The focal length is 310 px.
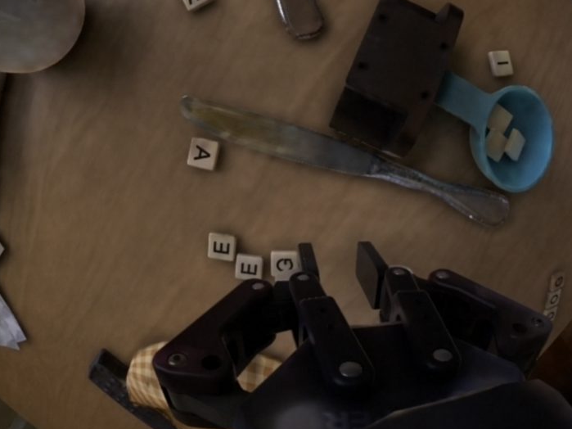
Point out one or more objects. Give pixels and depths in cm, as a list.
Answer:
- table knife (326, 151): 19.0 cm
- fork (290, 3): 16.2 cm

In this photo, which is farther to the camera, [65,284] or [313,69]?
[65,284]

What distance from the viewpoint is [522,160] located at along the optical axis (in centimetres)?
18.1

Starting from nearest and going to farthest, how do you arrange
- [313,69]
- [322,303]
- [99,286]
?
[322,303] < [313,69] < [99,286]

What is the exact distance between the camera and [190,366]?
0.075 m

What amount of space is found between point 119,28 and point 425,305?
0.243 m

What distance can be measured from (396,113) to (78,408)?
1.580 feet

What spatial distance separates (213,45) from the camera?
0.175 metres

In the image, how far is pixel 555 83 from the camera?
171 mm

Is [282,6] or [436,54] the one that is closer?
[436,54]

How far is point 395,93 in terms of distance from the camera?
139 millimetres

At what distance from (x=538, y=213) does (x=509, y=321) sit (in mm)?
188

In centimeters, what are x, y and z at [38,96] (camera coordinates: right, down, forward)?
(-20.1, -9.4, 18.2)

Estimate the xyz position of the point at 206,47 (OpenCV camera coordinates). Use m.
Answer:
(-0.052, -0.107, 0.175)

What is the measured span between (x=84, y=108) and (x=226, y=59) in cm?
11.3

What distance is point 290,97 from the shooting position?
0.606 ft

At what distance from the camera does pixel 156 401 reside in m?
0.204

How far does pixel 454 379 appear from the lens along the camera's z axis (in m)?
0.066
